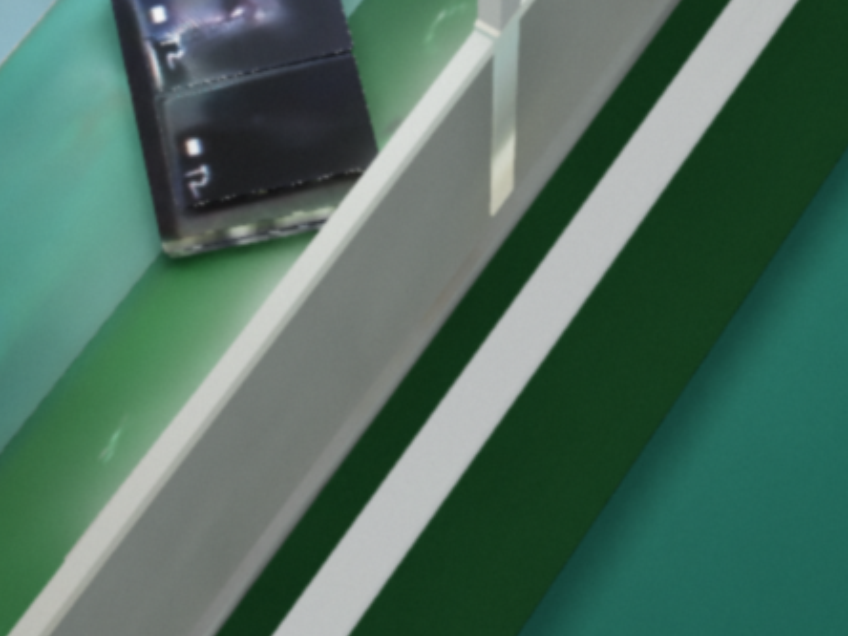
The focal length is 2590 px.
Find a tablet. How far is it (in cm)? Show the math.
Pixel: (304, 111)
Opposite edges: (166, 152), (368, 109)
Size in pixels = sqrt((368 - 166)^2 + (152 - 109)^2) = 207 px
True size ≈ 25.5 cm
Depth = focal length * true size / size in pixels = 2590 * 25.5 / 207 = 319.1 cm
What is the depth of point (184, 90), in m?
3.237
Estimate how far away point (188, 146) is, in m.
3.202
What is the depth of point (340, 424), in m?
3.049
